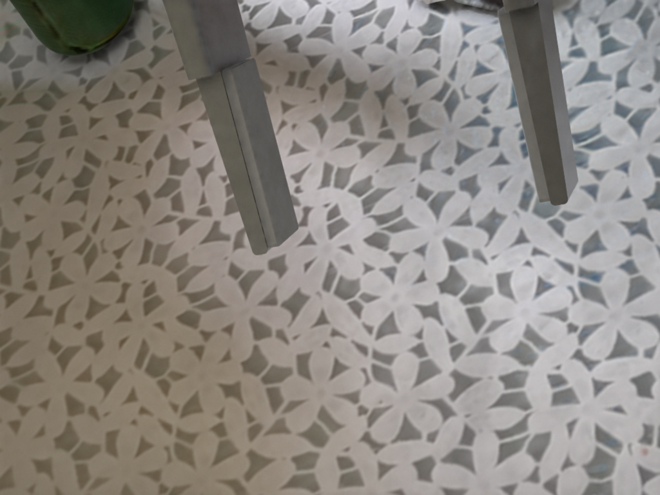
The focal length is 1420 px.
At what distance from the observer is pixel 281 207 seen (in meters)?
0.379

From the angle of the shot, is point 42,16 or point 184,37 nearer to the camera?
point 184,37

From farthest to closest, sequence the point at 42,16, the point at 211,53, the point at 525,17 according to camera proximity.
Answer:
the point at 42,16 > the point at 211,53 > the point at 525,17

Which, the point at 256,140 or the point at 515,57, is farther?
the point at 256,140

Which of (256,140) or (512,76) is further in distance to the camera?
(256,140)

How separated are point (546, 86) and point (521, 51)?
10 millimetres

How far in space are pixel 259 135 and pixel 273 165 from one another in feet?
0.033

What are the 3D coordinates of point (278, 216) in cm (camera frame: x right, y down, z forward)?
(-1.4, -0.8, 37.6)

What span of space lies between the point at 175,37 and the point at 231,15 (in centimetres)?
2.3

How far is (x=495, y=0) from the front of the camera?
1.883 ft

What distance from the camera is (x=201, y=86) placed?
0.365 m

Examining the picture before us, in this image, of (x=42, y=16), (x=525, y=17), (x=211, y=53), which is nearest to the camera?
(x=525, y=17)

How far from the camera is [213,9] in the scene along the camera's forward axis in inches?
14.36

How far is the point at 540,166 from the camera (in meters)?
0.346

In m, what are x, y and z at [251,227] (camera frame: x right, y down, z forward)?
(-0.021, -0.005, 0.373)

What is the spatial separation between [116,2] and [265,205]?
0.943 ft

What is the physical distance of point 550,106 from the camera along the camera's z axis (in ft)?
1.116

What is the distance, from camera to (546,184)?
0.347 meters

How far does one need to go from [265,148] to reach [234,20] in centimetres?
3.5

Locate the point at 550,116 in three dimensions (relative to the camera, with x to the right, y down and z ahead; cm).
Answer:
(5.3, -3.1, 34.1)

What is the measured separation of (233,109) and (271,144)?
0.018m

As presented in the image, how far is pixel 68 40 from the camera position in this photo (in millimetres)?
629

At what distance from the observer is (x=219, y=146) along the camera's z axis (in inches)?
14.52
